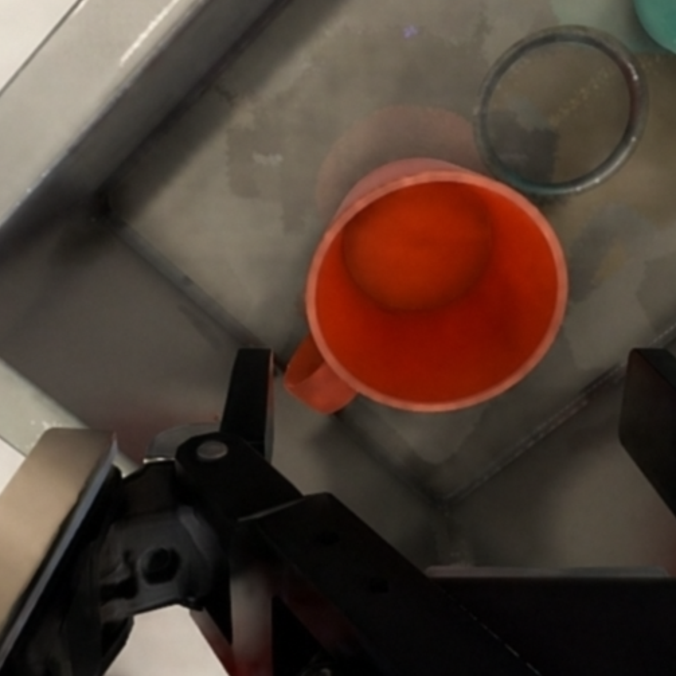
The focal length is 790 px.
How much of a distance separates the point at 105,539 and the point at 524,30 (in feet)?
0.502

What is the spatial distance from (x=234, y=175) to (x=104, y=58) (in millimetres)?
79

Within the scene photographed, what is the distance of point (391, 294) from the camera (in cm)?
21.6

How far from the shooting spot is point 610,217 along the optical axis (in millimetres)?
212

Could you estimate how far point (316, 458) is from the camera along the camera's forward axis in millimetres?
216

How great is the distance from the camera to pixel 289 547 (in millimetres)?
87

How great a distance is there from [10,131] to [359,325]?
0.099 metres

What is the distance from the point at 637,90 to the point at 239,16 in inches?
4.07

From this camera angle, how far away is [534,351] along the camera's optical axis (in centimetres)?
18.3

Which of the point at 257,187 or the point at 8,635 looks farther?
the point at 257,187

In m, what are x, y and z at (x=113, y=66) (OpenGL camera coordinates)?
(-0.037, 0.045, -0.126)

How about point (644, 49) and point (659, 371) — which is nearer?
point (659, 371)

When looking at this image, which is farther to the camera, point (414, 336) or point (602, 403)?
point (602, 403)

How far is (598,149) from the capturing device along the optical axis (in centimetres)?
20.5

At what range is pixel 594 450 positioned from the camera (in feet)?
0.730

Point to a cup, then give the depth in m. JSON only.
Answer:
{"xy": [386, 320], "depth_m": 0.212}

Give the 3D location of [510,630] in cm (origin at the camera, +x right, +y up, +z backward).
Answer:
(1.8, -3.0, -8.6)

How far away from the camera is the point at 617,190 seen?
20.9cm
